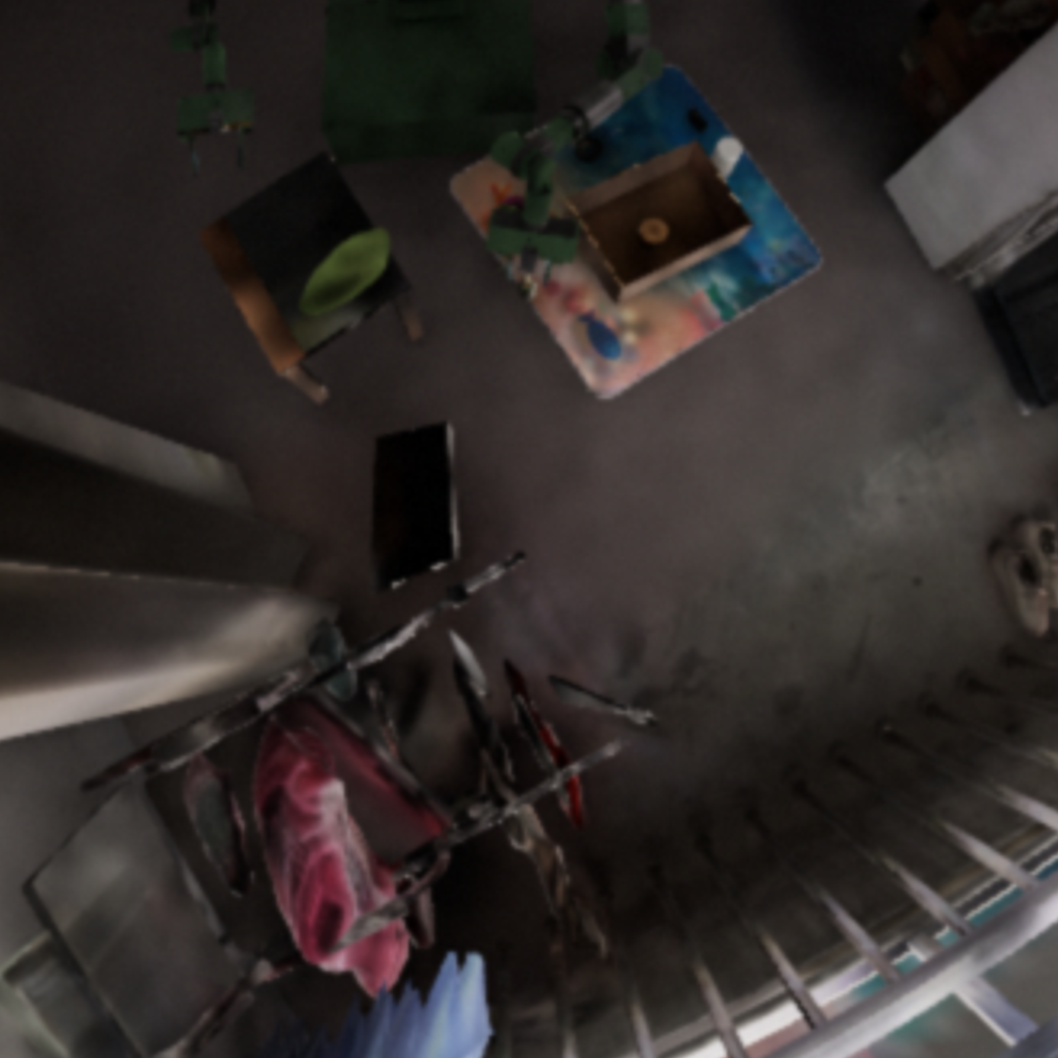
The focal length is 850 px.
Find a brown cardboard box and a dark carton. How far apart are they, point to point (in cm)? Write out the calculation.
Brown cardboard box: at (712, 223), depth: about 163.2 cm
Dark carton: at (419, 545), depth: about 187.6 cm
Difference in the image plane: about 91.8 cm
Depth difference = 187.6 - 163.2 = 24.4 cm
Total distance = sqrt(difference in the image plane^2 + depth difference^2) = sqrt(91.8^2 + 24.4^2) = 95.0 cm
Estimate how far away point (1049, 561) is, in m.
2.207
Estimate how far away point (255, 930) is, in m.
1.527
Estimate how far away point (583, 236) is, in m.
1.517
